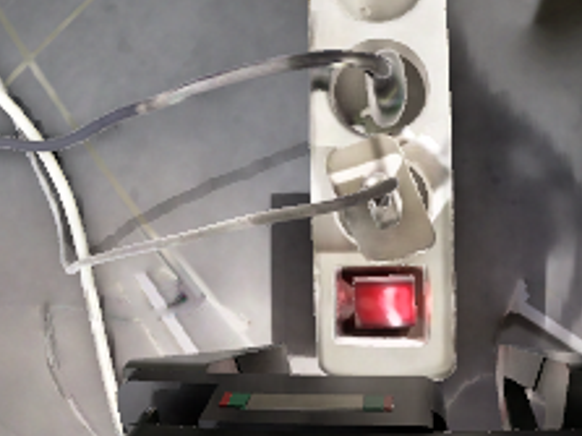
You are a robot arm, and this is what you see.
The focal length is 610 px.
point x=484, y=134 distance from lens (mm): 263
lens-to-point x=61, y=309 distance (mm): 293
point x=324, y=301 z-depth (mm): 235
